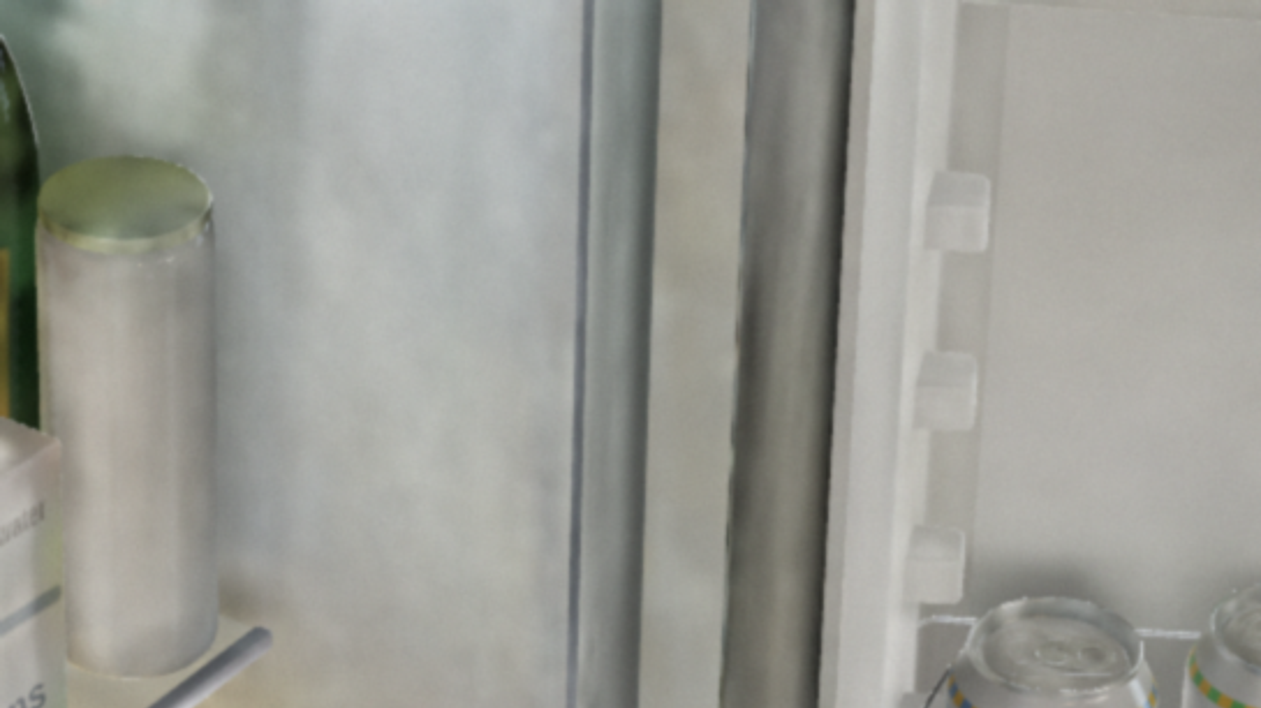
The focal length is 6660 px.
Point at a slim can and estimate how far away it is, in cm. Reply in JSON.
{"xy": [96, 343], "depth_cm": 207.4}
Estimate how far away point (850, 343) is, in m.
1.992
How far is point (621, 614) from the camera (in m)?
2.139
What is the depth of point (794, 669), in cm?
206.2
